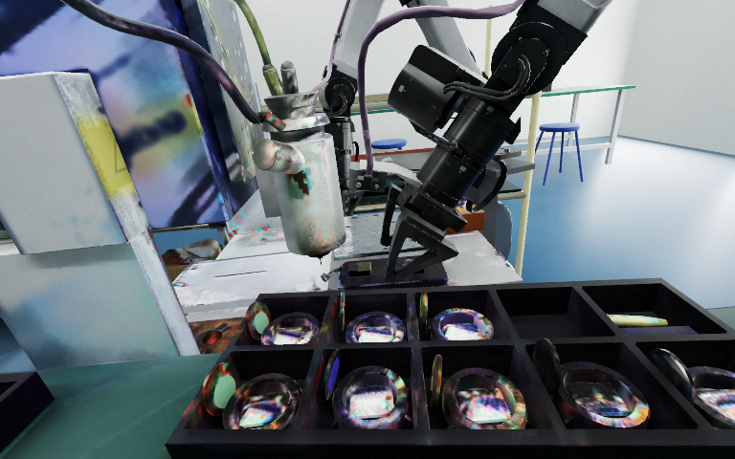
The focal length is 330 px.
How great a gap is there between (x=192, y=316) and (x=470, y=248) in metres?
0.40

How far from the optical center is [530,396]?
19.4 centimetres

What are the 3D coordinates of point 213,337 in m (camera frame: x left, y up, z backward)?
(0.187, -0.131, -0.400)

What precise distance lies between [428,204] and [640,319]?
0.19 m

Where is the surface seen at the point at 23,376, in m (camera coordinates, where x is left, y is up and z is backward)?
(0.246, -0.105, -0.235)

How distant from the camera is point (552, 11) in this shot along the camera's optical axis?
262mm

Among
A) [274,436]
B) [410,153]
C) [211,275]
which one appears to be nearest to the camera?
[274,436]

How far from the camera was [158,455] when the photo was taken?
20.2 centimetres

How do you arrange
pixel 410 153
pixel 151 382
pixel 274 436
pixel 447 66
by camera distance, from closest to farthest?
pixel 274 436 → pixel 151 382 → pixel 447 66 → pixel 410 153

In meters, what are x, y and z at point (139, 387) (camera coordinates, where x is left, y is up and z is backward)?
(0.176, -0.122, -0.253)

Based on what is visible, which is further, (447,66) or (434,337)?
(447,66)

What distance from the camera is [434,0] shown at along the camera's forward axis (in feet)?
1.92

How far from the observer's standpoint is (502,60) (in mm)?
275

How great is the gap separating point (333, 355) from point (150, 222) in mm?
178

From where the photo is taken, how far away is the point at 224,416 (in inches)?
7.96

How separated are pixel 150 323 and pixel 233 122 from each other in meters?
0.18

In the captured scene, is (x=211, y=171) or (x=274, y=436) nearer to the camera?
(x=274, y=436)

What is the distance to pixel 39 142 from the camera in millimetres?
205

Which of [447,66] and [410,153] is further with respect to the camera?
[410,153]

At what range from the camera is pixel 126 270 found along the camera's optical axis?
9.74 inches

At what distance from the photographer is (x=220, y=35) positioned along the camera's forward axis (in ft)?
0.80

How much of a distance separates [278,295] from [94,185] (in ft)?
0.52

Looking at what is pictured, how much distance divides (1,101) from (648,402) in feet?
1.39
